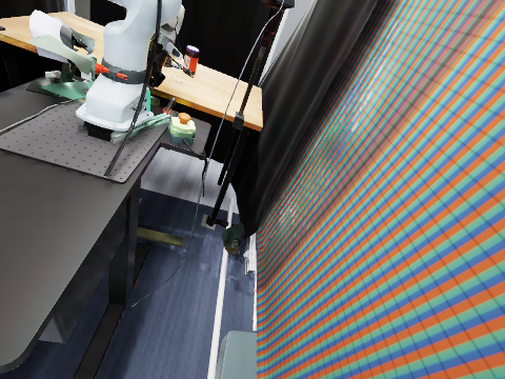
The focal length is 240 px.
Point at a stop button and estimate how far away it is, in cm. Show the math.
Position in the image: (184, 128)
Edge pixels: (180, 144), (183, 112)
Apparent size = sqrt((183 - 180)^2 + (144 - 112)^2) = 32 px
True size ≈ 10.8 cm
Depth = focal length * true size / apparent size = 240 * 10.8 / 32 = 81.0 cm
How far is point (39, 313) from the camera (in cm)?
38.0
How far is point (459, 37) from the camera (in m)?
0.568
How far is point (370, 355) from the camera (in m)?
0.556
